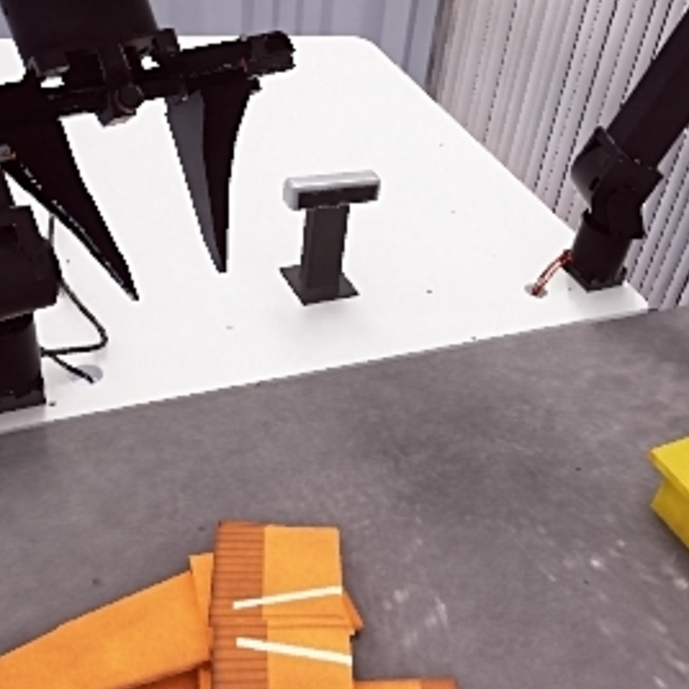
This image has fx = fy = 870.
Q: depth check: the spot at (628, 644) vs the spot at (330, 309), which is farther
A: spot at (330, 309)
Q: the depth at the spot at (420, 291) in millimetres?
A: 894
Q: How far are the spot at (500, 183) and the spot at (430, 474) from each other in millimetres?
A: 524
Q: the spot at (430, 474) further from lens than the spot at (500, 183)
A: No.
